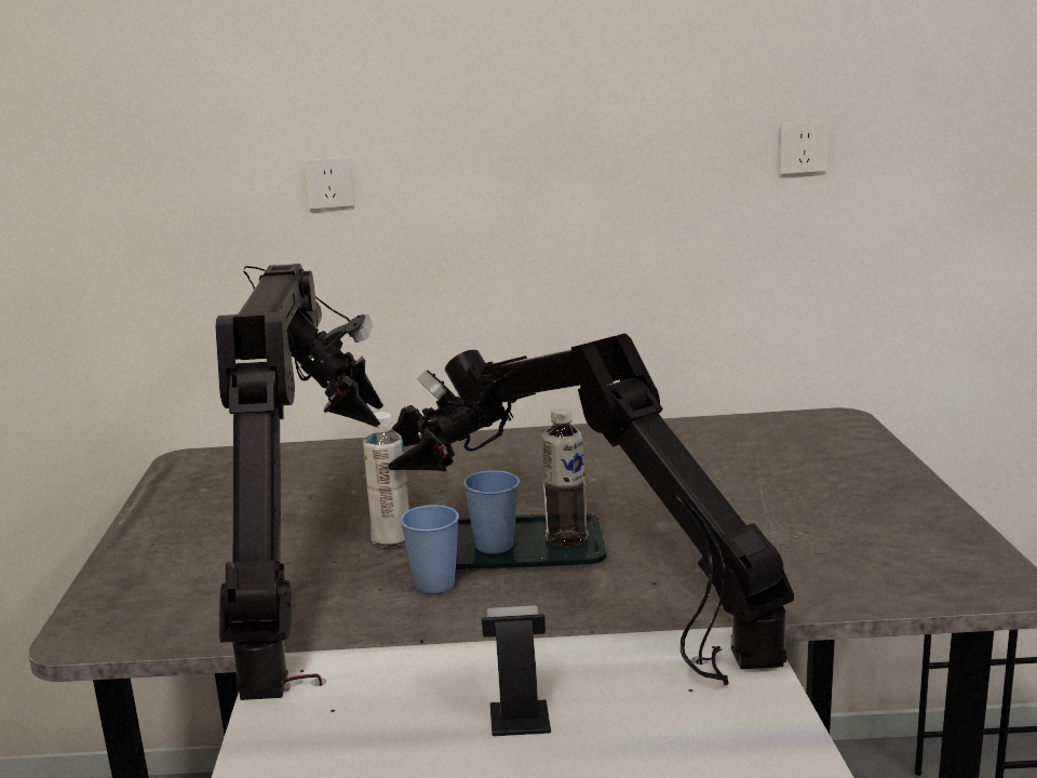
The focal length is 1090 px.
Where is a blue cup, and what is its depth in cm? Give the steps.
Position in the image: (497, 526)
Edges: (491, 470), (491, 554)
Size in the image = 554 - 470 = 84 px
True size ≈ 12.7 cm
Depth = focal length × true size / size in the image = 1090 × 12.7 / 84 = 164.8 cm
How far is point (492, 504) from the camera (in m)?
1.594
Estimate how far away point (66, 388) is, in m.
2.140
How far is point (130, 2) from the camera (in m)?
1.922
